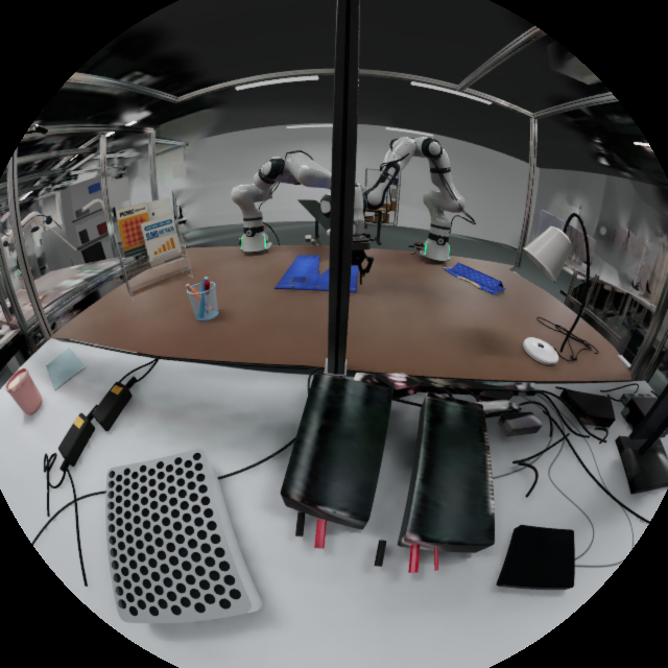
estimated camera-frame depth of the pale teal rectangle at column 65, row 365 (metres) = 0.471
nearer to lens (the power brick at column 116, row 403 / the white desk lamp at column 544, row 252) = power brick
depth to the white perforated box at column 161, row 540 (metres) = 0.183
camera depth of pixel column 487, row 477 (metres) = 0.274
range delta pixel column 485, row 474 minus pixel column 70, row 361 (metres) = -0.212
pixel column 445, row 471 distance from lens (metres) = 0.293
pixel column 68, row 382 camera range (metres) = 0.424
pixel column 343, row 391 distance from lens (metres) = 0.428
